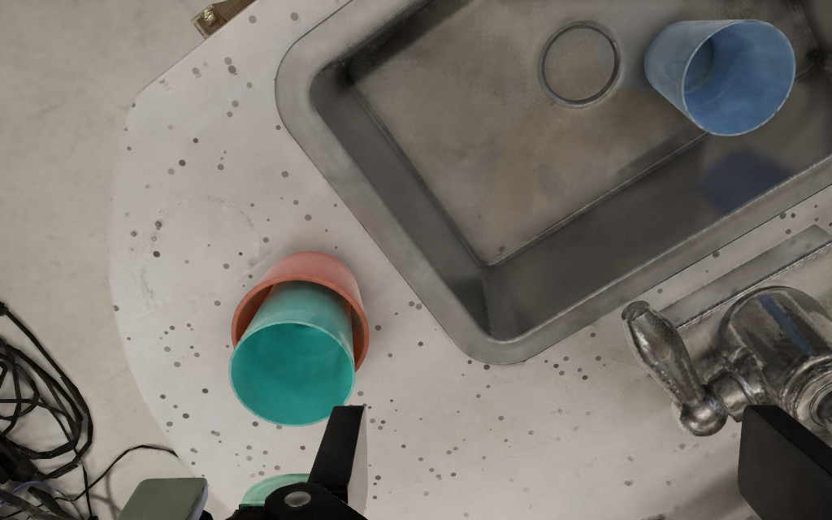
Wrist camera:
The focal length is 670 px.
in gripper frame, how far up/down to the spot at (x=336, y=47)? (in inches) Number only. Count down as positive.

-3.9

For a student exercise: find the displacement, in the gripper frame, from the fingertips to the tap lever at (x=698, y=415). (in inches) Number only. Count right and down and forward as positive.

[+3.6, +2.3, +4.9]

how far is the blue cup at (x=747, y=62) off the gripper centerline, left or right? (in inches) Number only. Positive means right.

+4.9

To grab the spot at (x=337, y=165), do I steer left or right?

left

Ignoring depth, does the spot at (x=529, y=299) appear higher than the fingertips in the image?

yes

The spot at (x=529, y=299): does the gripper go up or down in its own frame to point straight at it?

down

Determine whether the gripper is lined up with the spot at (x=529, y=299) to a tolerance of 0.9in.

no

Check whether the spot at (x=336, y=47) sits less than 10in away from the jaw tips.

yes

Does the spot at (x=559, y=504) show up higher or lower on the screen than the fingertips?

lower

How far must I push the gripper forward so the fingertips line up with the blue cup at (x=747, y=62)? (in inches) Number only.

7.1

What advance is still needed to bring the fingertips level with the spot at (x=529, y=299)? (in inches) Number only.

7.4

